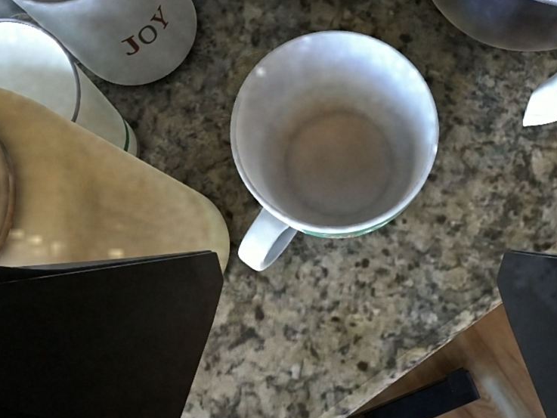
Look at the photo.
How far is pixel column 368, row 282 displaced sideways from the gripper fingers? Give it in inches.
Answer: right: 0.5
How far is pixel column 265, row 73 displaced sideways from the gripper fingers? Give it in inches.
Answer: left: 2.1
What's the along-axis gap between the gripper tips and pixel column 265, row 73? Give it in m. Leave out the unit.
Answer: 0.184
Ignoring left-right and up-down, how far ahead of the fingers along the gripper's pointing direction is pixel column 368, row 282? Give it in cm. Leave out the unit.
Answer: 14.4
